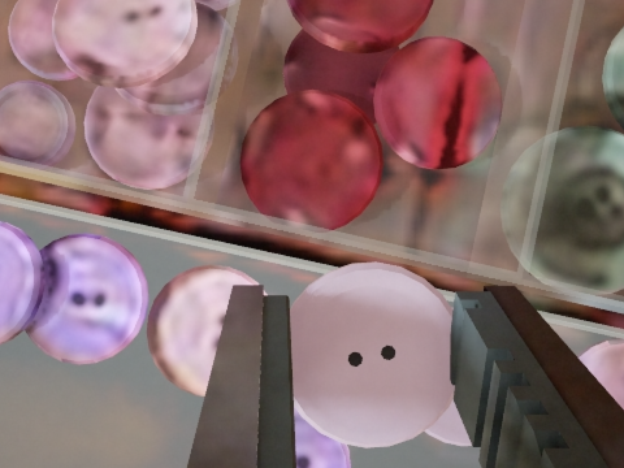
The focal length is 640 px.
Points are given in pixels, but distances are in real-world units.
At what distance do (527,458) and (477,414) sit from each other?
0.013 m

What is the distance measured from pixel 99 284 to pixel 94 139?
0.026 metres

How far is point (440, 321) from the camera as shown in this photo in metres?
0.076

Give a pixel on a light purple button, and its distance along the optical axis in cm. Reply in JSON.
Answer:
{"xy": [94, 273], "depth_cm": 11.2}

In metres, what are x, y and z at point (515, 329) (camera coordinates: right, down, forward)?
(0.021, 0.010, 0.067)

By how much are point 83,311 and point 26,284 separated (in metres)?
0.011

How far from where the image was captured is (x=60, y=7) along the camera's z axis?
109mm

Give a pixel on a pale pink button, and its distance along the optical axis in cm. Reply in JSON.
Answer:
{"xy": [369, 332], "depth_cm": 7.6}

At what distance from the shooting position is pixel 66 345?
11.1cm

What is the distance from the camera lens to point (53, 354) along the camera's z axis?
11.1 centimetres

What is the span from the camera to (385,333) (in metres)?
0.076

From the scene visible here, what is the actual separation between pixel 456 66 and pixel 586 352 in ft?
0.181

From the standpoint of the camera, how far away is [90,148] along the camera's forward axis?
0.113m

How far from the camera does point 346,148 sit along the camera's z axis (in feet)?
0.369

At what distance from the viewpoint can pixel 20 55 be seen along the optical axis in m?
0.114

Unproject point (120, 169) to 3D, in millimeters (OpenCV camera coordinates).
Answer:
(-34, -12, 113)

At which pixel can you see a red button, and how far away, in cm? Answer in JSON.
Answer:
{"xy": [320, 176], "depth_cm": 11.3}

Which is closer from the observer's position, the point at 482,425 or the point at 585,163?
the point at 482,425

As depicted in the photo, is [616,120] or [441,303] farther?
[616,120]
